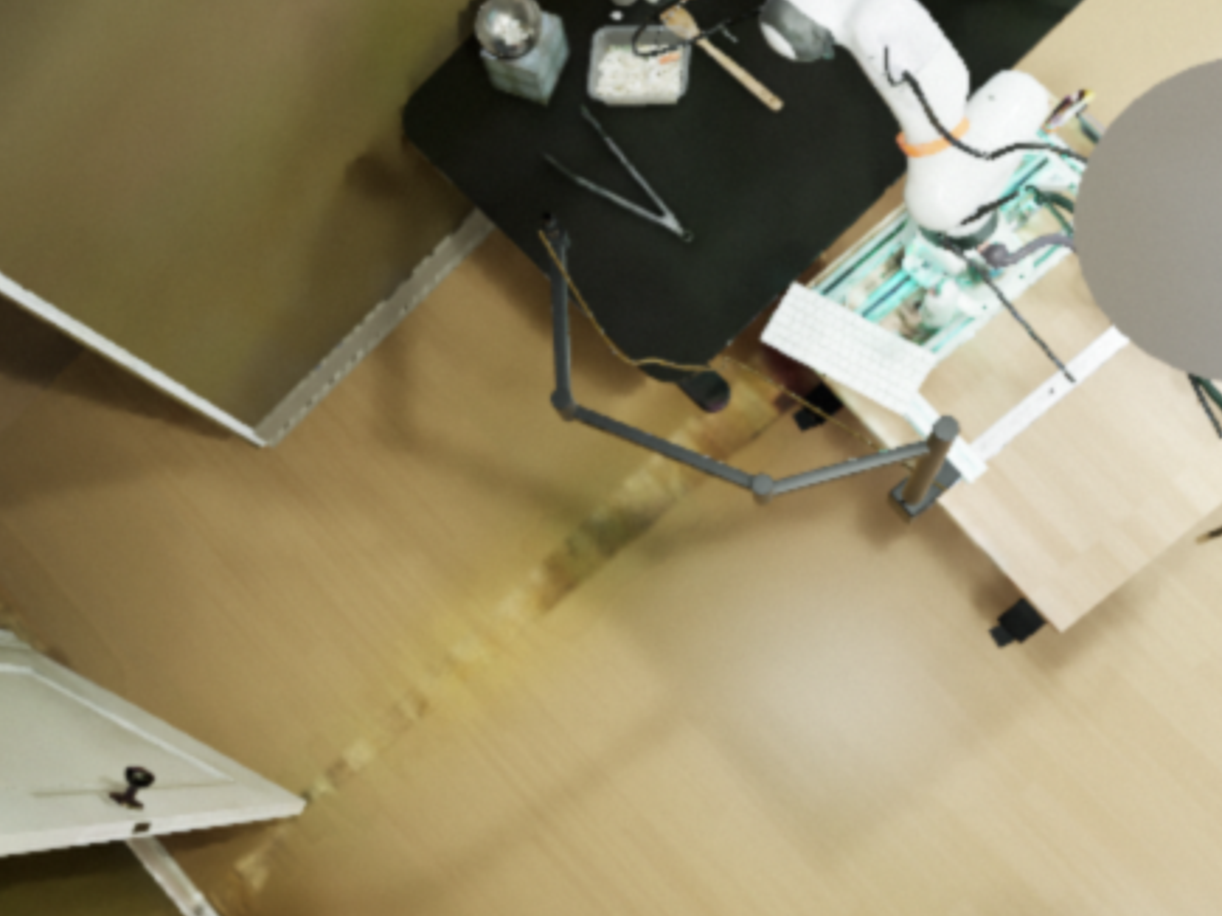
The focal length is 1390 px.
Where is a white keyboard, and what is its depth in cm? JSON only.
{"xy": [855, 361], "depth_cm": 239.8}
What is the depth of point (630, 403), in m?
3.283
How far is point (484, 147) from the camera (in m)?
2.678
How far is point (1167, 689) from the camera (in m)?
2.980
